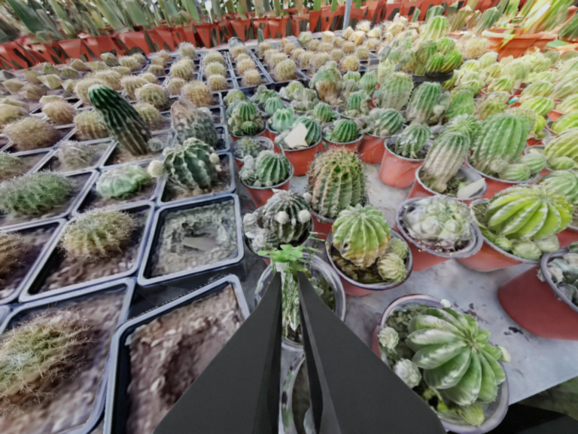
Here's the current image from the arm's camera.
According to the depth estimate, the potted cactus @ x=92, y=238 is 24.9 cm from the camera.
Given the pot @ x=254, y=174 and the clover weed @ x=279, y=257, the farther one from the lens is the pot.
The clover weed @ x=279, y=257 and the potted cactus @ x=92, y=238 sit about 31.4 cm from each other.
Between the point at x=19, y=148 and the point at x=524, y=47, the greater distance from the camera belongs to the point at x=524, y=47.
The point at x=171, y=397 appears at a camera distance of 17.8 cm.
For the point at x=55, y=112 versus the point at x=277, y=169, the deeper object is the point at x=55, y=112.
